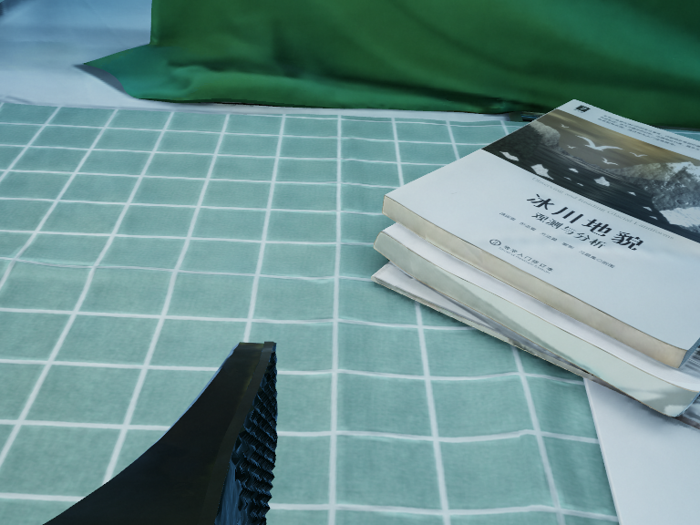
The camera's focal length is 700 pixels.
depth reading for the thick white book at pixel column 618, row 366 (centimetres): 33.6
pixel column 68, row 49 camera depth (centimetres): 70.2
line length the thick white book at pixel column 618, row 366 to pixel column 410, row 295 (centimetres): 11.7
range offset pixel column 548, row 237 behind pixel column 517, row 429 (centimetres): 7.3
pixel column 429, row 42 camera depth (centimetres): 61.5
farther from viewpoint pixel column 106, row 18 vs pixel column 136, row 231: pixel column 106, row 18
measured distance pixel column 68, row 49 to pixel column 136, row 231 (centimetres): 35.7
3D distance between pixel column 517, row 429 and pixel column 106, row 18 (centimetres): 68.2
